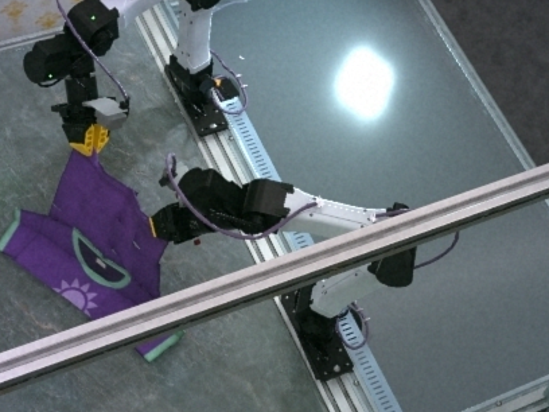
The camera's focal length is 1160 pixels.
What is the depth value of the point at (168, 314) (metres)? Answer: 1.15
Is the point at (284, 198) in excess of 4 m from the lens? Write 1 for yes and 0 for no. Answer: 0
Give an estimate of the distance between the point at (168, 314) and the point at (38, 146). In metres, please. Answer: 1.36
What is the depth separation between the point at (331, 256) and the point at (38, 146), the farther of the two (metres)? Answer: 1.23
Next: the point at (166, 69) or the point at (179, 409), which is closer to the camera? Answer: point at (179, 409)
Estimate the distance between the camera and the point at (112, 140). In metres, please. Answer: 2.46
